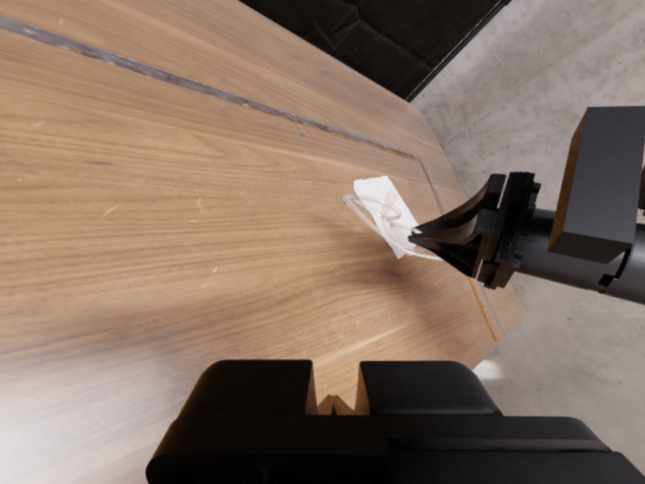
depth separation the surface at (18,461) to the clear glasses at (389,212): 154 millimetres
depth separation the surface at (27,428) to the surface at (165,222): 88 millimetres
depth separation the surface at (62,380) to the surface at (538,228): 40 millimetres
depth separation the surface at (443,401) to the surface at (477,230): 159 millimetres
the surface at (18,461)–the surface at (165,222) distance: 168 millimetres
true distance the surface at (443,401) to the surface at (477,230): 190 millimetres
